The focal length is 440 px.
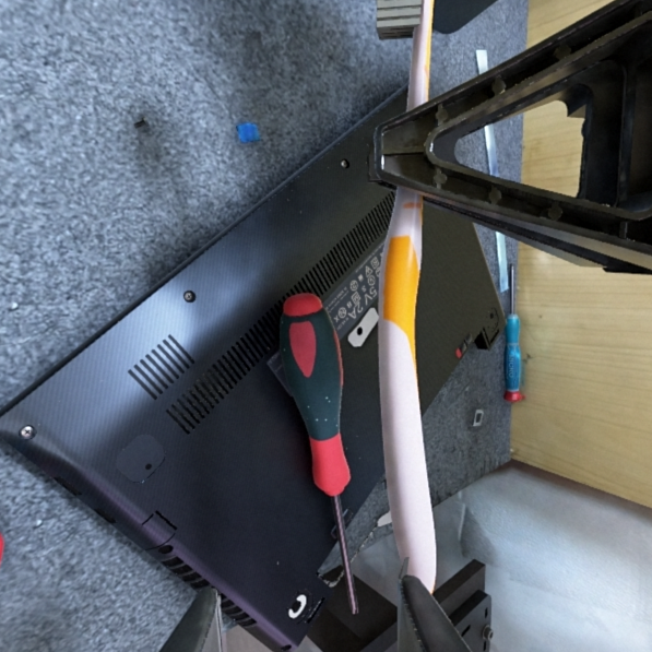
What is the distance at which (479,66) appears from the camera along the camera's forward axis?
0.350 meters

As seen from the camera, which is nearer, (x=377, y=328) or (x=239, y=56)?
(x=239, y=56)

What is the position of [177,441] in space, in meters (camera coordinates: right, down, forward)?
(-0.067, 0.051, 0.191)

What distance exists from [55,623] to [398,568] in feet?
1.735

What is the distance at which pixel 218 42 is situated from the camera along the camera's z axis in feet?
0.678

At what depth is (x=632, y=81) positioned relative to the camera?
103 mm

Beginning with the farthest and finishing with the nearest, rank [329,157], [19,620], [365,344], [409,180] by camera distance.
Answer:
[365,344], [329,157], [19,620], [409,180]

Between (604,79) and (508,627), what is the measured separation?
1.863 ft

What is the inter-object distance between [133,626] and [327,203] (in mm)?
233

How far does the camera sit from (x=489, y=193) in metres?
0.109

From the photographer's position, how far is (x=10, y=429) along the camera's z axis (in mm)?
155

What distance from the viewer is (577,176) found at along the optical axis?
1.250 feet

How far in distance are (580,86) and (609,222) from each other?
1.87 inches

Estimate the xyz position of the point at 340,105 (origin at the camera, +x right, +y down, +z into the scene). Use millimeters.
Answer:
(7, -133, 261)

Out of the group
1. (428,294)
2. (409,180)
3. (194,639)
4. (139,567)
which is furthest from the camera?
(428,294)

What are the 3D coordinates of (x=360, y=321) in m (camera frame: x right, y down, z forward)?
(0.020, -0.004, 0.261)

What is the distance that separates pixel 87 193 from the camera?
176 mm

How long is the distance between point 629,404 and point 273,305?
0.324m

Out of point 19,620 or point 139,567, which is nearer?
point 19,620

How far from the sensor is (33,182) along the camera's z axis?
0.163 m

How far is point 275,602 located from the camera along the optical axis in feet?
0.782

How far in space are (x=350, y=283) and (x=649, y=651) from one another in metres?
0.436
